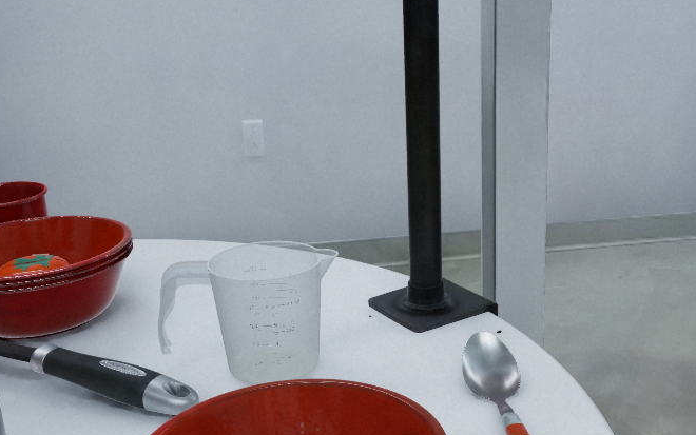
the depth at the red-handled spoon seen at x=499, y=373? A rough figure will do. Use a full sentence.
The camera's distance to the red-handled spoon seen at x=499, y=373 comes out to 62 cm.

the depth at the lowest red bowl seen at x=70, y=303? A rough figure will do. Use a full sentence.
The camera's distance to the lowest red bowl seen at x=70, y=303 comes out to 73 cm.

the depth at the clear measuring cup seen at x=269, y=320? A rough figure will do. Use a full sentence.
The camera's distance to the clear measuring cup seen at x=269, y=320 comes out to 62 cm.

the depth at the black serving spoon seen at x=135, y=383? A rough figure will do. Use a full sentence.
The camera's distance to the black serving spoon seen at x=135, y=383 comes out to 61 cm.

